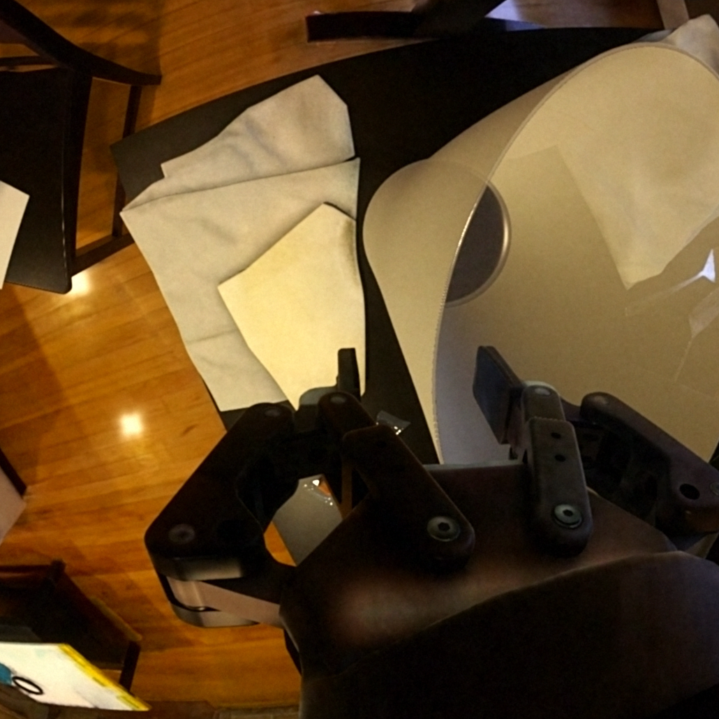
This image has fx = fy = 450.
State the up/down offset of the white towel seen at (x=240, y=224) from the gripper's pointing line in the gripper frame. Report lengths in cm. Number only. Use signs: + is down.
-1.6
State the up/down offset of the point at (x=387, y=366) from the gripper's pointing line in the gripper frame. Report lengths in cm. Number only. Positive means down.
+14.7
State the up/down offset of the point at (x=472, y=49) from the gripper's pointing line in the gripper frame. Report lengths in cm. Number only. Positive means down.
-20.9
